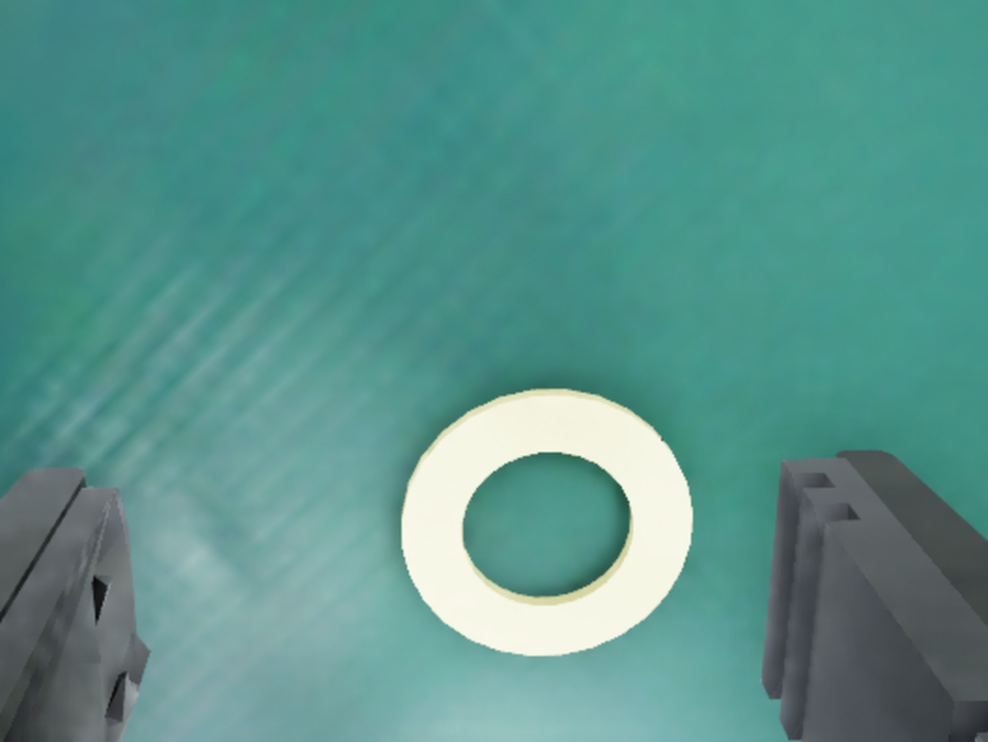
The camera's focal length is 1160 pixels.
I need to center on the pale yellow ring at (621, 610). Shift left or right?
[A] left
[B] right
B
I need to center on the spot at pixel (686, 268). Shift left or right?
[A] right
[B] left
A
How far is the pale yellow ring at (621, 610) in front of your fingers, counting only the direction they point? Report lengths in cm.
1.9 cm.
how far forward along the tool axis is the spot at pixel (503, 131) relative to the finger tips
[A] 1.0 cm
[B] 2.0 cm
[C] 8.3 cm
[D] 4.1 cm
B
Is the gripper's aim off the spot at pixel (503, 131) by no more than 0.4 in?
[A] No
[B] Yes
A
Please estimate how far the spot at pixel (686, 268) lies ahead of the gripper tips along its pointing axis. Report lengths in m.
0.020 m.
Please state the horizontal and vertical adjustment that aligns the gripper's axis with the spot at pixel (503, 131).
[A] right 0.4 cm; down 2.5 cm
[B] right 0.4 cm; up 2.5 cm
B
